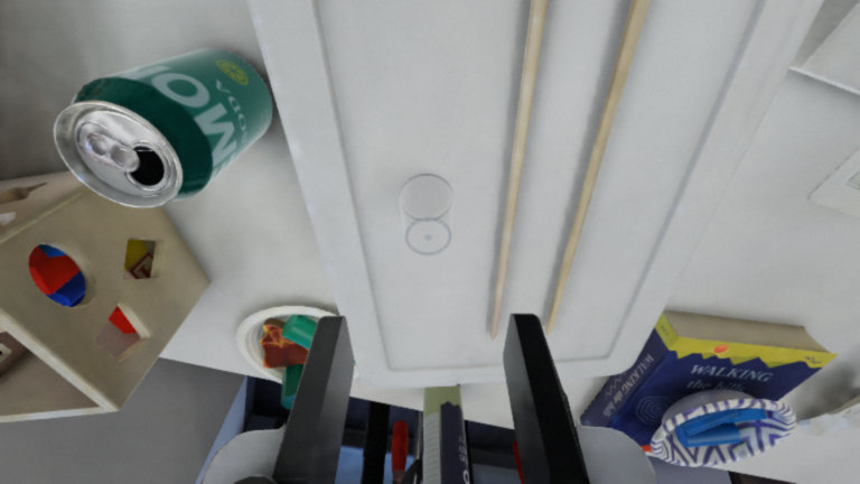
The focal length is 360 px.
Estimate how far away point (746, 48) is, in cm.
13.5
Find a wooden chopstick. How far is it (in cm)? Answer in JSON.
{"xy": [535, 14], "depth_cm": 12.2}
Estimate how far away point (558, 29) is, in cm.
13.2
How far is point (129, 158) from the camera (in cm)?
17.3
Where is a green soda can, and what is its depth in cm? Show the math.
Location: (168, 150)
Opposite edges: (147, 65), (185, 199)
Span in the image = sqrt((185 - 147)**2 + (199 - 65)**2) = 139 px
Real span ~ 6.9 cm
Distance = focal length * real span / span in the image = 360 * 6.9 / 139 = 17.9 cm
